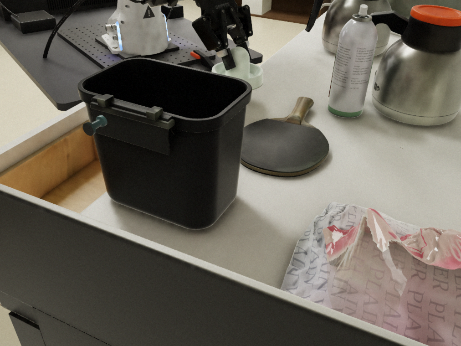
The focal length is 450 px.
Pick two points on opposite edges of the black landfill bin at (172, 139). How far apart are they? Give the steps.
Actual size: about 19.7 cm
Edge pixels: (141, 211), (173, 63)
Size in pixels = sqrt((173 - 141)^2 + (211 - 63)^2) = 151 px
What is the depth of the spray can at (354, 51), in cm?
76.0
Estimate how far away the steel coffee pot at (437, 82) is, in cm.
75.9
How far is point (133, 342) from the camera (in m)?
0.41
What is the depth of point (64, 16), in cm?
112.8
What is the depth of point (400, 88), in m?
0.79
